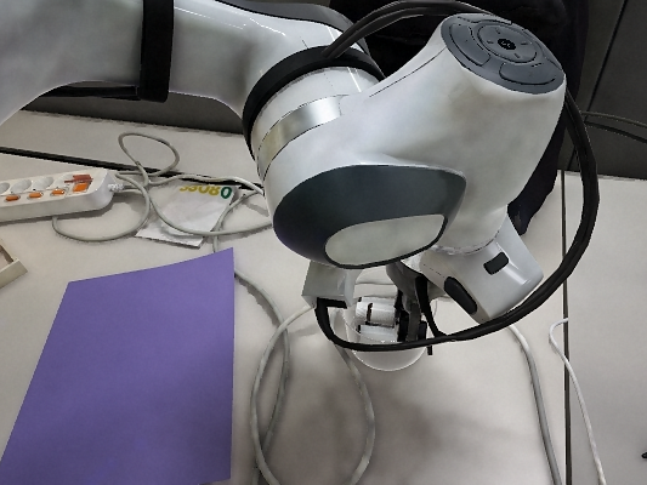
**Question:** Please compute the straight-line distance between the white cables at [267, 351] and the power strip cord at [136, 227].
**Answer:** around 13.9 inches

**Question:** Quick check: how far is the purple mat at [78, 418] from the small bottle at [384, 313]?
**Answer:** around 15.0 inches

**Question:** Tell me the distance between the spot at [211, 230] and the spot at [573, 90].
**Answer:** around 22.7 inches

